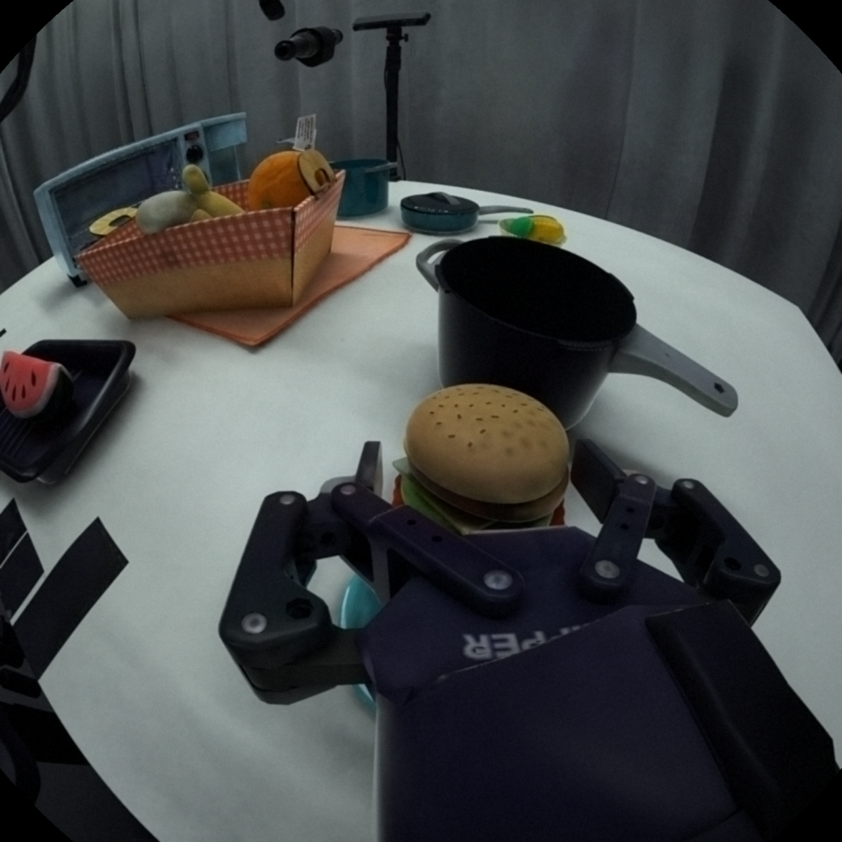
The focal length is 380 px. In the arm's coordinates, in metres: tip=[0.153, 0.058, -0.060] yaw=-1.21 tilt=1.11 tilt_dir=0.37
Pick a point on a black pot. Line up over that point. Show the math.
Black pot: at (516, 343)
Where the gripper would land: (475, 454)
Error right in the image ~ 0.017 m
Error up in the image ~ 0.028 m
Image right, in the arm's axes = (cos(yaw), sin(yaw)) = (cos(-1.21), sin(-1.21)) = (0.353, -0.936)
Image up, in the arm's axes = (-sin(yaw), cos(yaw)) = (0.936, 0.353)
Move = error right * image right + error up * image up = 0.017 * (0.353, -0.936) + 0.028 * (0.936, 0.353) = (0.032, -0.006) m
New position = tip + move = (0.153, 0.058) + (0.032, -0.006) = (0.185, 0.052) m
Length of the move = sqrt(0.032**2 + (-0.006)**2) = 0.033 m
Lined up before the move (within 0.02 m)? 0.033 >= 0.02, so no
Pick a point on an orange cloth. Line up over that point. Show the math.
Orange cloth: at (371, 249)
Where the gripper would land: (475, 454)
Error right in the image ~ -0.077 m
Error up in the image ~ 0.327 m
Image right, in the arm's axes = (cos(yaw), sin(yaw)) = (cos(-1.21), sin(-1.21)) = (0.353, -0.936)
Image up, in the arm's axes = (-sin(yaw), cos(yaw)) = (0.936, 0.353)
Move = error right * image right + error up * image up = -0.077 * (0.353, -0.936) + 0.327 * (0.936, 0.353) = (0.279, 0.188) m
New position = tip + move = (0.153, 0.058) + (0.279, 0.188) = (0.432, 0.246) m
Length of the move = sqrt(0.279**2 + 0.188**2) = 0.336 m
Lined up before the move (within 0.02 m)? 0.336 >= 0.02, so no
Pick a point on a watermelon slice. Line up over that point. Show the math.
Watermelon slice: at (35, 400)
Where the gripper would land: (475, 454)
Error right in the image ~ -0.337 m
Error up in the image ~ 0.041 m
Image right, in the arm's axes = (cos(yaw), sin(yaw)) = (cos(-1.21), sin(-1.21)) = (0.353, -0.936)
Image up, in the arm's axes = (-sin(yaw), cos(yaw)) = (0.936, 0.353)
Move = error right * image right + error up * image up = -0.337 * (0.353, -0.936) + 0.041 * (0.936, 0.353) = (-0.081, 0.330) m
New position = tip + move = (0.153, 0.058) + (-0.081, 0.330) = (0.072, 0.388) m
Length of the move = sqrt((-0.081)**2 + 0.330**2) = 0.340 m
Lined up before the move (within 0.02 m)? 0.340 >= 0.02, so no
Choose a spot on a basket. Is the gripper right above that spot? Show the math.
Basket: at (233, 277)
Where the gripper would land: (475, 454)
Error right in the image ~ -0.187 m
Error up in the image ~ 0.185 m
Image right, in the arm's axes = (cos(yaw), sin(yaw)) = (cos(-1.21), sin(-1.21)) = (0.353, -0.936)
Image up, in the arm's axes = (-sin(yaw), cos(yaw)) = (0.936, 0.353)
Move = error right * image right + error up * image up = -0.187 * (0.353, -0.936) + 0.185 * (0.936, 0.353) = (0.107, 0.240) m
New position = tip + move = (0.153, 0.058) + (0.107, 0.240) = (0.260, 0.298) m
Length of the move = sqrt(0.107**2 + 0.240**2) = 0.263 m
Lined up (within 0.02 m)? 0.263 >= 0.02, so no
